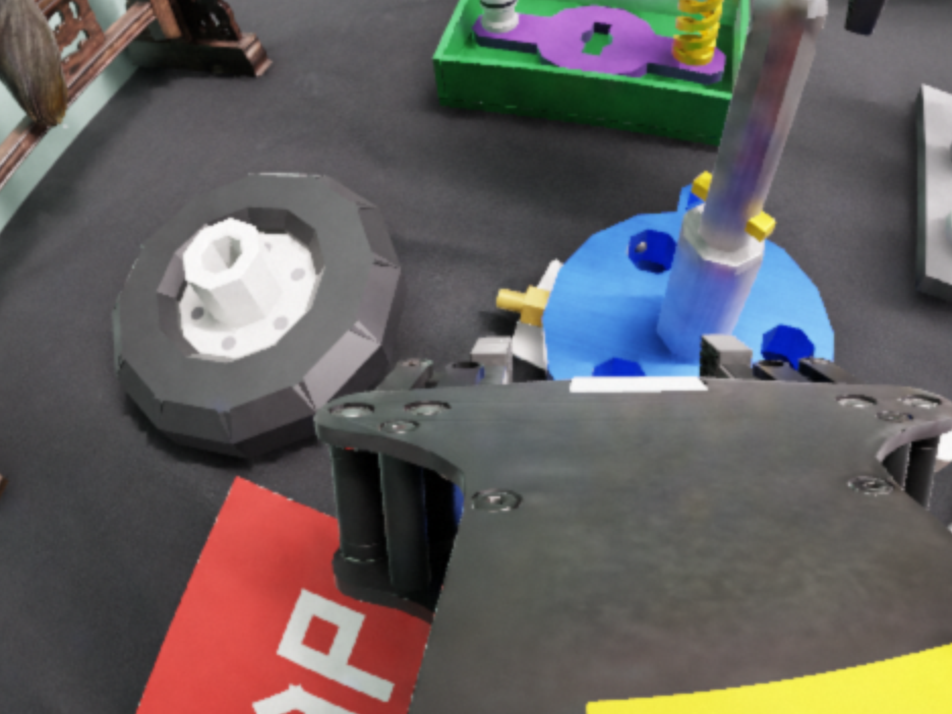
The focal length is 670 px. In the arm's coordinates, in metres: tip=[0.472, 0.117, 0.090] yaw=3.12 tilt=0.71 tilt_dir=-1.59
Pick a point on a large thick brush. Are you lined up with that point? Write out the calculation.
Large thick brush: at (13, 33)
Spot straight below the gripper: (592, 472)
Error right in the picture ≈ -0.227 m
Error up in the picture ≈ 0.125 m
Picture right, in the arm's axes = (cos(yaw), sin(yaw)) = (cos(3.12), sin(3.12)) = (-1.000, 0.022)
Picture up, in the arm's axes = (-sin(yaw), cos(yaw)) = (-0.022, -1.000)
Move = error right · picture right + error up · picture up = -0.227 · (-1.000, 0.022) + 0.125 · (-0.022, -1.000) = (0.224, -0.130) m
Goal = tip + move = (0.472, 0.117) + (0.224, -0.130) = (0.696, -0.013) m
Length of the move = √(0.224² + (-0.130)²) = 0.259 m
Lined up (within 0.02 m)? 0.259 ≥ 0.02, so no
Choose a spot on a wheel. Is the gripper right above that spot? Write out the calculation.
Wheel: at (265, 324)
Spot straight below the gripper: (592, 472)
Error right in the picture ≈ -0.115 m
Error up in the picture ≈ 0.045 m
Picture right, in the arm's axes = (cos(yaw), sin(yaw)) = (cos(3.12), sin(3.12)) = (-1.000, 0.022)
Picture up, in the arm's axes = (-sin(yaw), cos(yaw)) = (-0.022, -1.000)
Move = error right · picture right + error up · picture up = -0.115 · (-1.000, 0.022) + 0.045 · (-0.022, -1.000) = (0.114, -0.048) m
Goal = tip + move = (0.472, 0.117) + (0.114, -0.048) = (0.586, 0.069) m
Length of the move = √(0.114² + (-0.048)²) = 0.124 m
Lined up (within 0.02 m)? 0.124 ≥ 0.02, so no
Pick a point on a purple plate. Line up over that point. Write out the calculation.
Purple plate: at (623, 33)
Spot straight below the gripper: (592, 472)
Error right in the picture ≈ 0.023 m
Error up in the picture ≈ 0.206 m
Picture right, in the arm's axes = (cos(yaw), sin(yaw)) = (cos(3.12), sin(3.12)) = (-1.000, 0.022)
Picture up, in the arm's axes = (-sin(yaw), cos(yaw)) = (-0.022, -1.000)
Move = error right · picture right + error up · picture up = 0.023 · (-1.000, 0.022) + 0.206 · (-0.022, -1.000) = (-0.028, -0.205) m
Goal = tip + move = (0.472, 0.117) + (-0.028, -0.205) = (0.444, -0.088) m
Length of the move = √((-0.028)² + (-0.205)²) = 0.207 m
Lined up before the move (within 0.02 m)? 0.207 ≥ 0.02, so no
